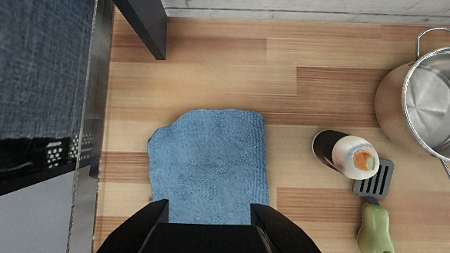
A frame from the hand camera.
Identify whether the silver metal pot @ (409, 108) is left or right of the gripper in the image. right
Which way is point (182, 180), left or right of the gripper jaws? left
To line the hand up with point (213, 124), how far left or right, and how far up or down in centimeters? 0.3 centimeters right / 6.1 centimeters up
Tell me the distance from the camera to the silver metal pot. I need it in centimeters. approximately 15.6 centimeters
